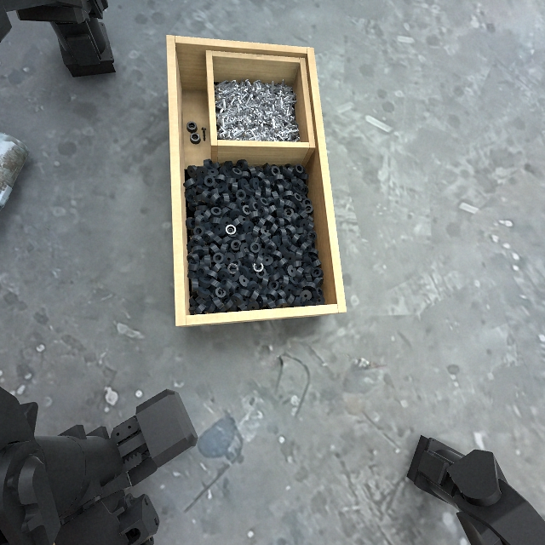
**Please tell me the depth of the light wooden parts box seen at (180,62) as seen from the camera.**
41.9 centimetres

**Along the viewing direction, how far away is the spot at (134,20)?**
48.1 centimetres

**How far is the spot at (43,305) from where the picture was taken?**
38.7 centimetres

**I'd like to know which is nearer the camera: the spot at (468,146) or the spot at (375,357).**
the spot at (375,357)

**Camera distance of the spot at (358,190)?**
49.6 centimetres

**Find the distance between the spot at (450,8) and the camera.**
60.6 centimetres

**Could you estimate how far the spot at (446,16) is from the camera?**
60.1 centimetres

